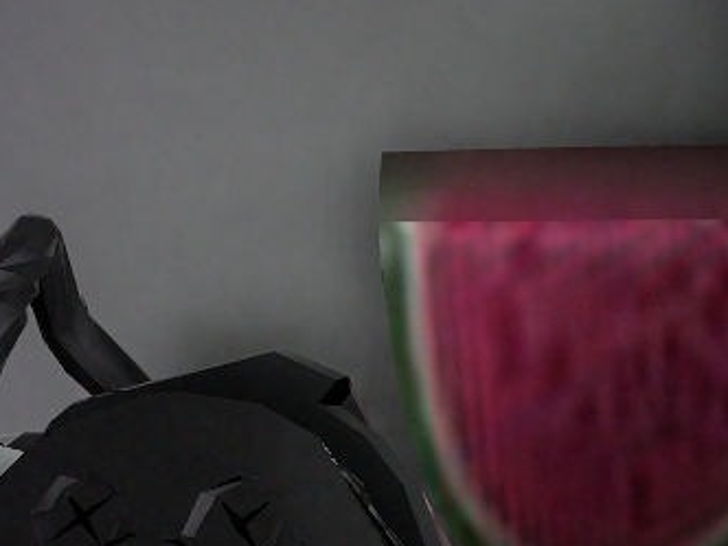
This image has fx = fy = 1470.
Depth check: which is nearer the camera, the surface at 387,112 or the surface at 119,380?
the surface at 119,380
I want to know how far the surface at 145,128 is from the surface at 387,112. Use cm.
2.8 centimeters
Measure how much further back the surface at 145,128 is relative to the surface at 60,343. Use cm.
10.5 centimeters
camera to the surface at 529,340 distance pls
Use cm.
16.3 centimeters
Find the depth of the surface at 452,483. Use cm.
16.5 centimeters
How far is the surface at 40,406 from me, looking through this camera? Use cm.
18.1 centimeters
